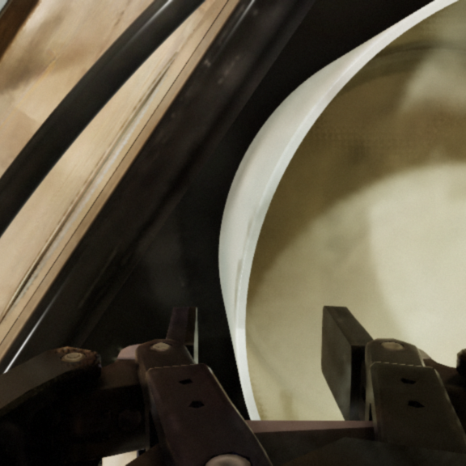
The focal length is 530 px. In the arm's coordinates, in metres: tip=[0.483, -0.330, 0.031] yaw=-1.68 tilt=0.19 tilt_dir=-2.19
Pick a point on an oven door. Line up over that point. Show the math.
Oven door: at (137, 37)
Where the gripper would land: (245, 313)
Error right in the image: about -0.030 m
Error up in the image: about 0.115 m
Image right, in the arm's axes = (cos(yaw), sin(yaw)) = (cos(-1.68), sin(-1.68)) = (-0.109, -0.994)
Image up, in the arm's axes = (-sin(yaw), cos(yaw)) = (0.994, -0.109)
Move = error right * image right + error up * image up = -0.030 * (-0.109, -0.994) + 0.115 * (0.994, -0.109) = (0.118, 0.017) m
Goal = tip + move = (0.483, -0.330) + (0.118, 0.017) = (0.601, -0.313) m
Length of the move = sqrt(0.118^2 + 0.017^2) = 0.119 m
Lined up before moving (within 0.02 m)? 0.119 >= 0.02, so no
